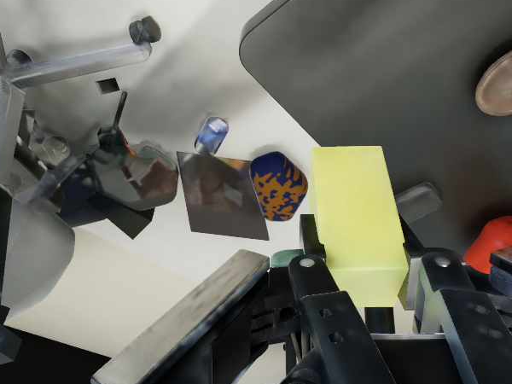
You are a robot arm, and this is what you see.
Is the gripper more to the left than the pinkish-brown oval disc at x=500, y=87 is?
Yes
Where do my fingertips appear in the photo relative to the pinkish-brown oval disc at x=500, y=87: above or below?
Below
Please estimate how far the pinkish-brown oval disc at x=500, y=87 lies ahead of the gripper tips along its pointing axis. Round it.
Around 4 in
